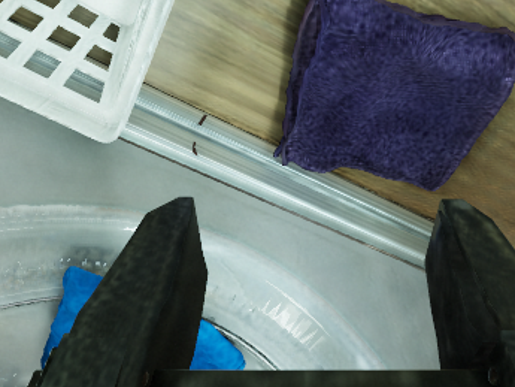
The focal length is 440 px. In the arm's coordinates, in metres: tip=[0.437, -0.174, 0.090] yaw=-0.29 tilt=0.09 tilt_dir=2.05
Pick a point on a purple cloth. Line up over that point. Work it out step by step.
Purple cloth: at (378, 109)
Where the gripper would land: (328, 18)
Error right in the picture: about 0.029 m
Error up in the picture: about -0.051 m
Picture right, in the arm's axes = (cos(yaw), sin(yaw)) = (cos(-0.29), sin(-0.29)) = (0.958, -0.286)
Picture up, in the arm's axes = (-sin(yaw), cos(yaw)) = (0.286, 0.958)
Move = error right * picture right + error up * picture up = 0.029 * (0.958, -0.286) + (-0.051) * (0.286, 0.958) = (0.013, -0.057) m
Target = tip + move = (0.437, -0.174) + (0.013, -0.057) = (0.450, -0.231) m
Distance to move = sqrt(0.013^2 + (-0.057)^2) = 0.058 m
Lined up before the move (within 0.02 m)? 0.058 >= 0.02, so no
